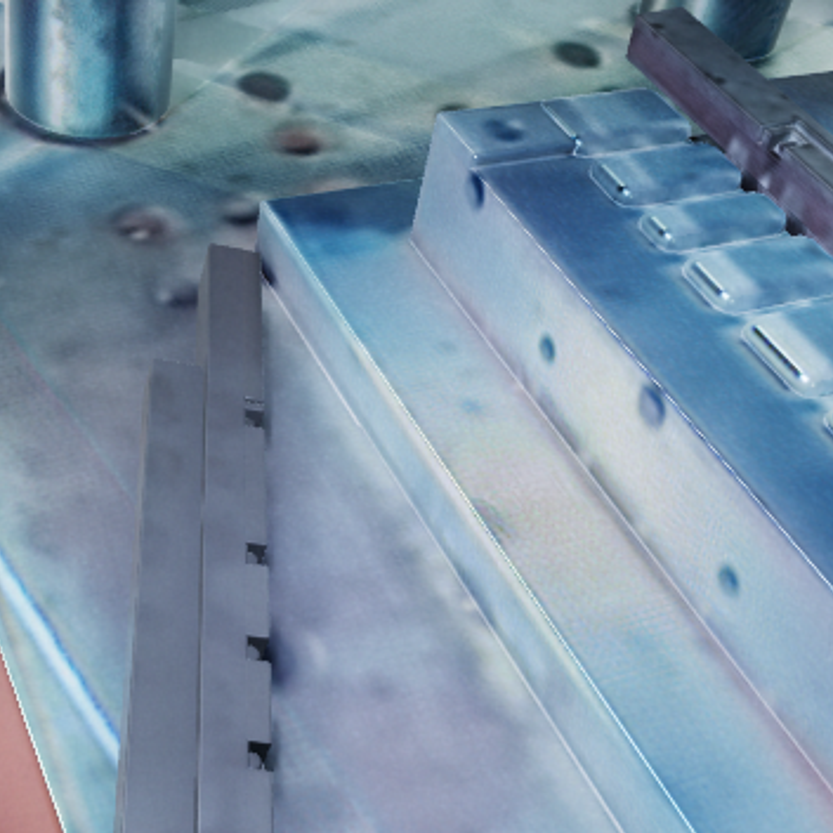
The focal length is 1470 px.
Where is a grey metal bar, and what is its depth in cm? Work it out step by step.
Location: (185, 600)
Opposite edges: (132, 546), (266, 546)
Size in the image = 266 − 132 = 134 px
Physical size ≈ 2.3 cm
Distance from the camera = focal length × physical size / size in the image = 1470 × 2.3 / 134 = 25.2 cm
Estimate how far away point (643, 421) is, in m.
0.26
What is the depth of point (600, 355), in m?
0.27
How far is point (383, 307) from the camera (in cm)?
30.8
